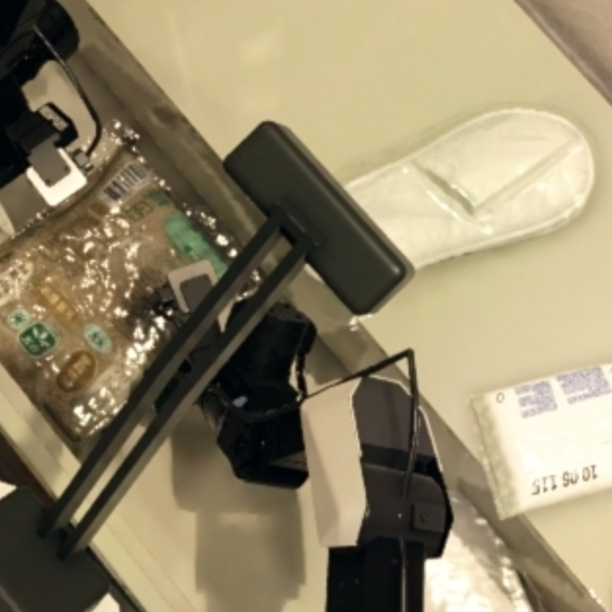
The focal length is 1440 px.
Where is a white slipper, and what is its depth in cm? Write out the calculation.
Location: (489, 202)
Edges: (453, 117), (503, 249)
Apparent span = sqrt((503 - 453)**2 + (249 - 117)**2) = 141 px
Actual span ~ 12.6 cm
Distance from the camera = focal length * actual span / apparent span = 1440 * 12.6 / 141 = 128.7 cm
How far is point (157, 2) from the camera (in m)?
1.312
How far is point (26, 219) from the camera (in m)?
1.433
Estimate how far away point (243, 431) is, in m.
1.165
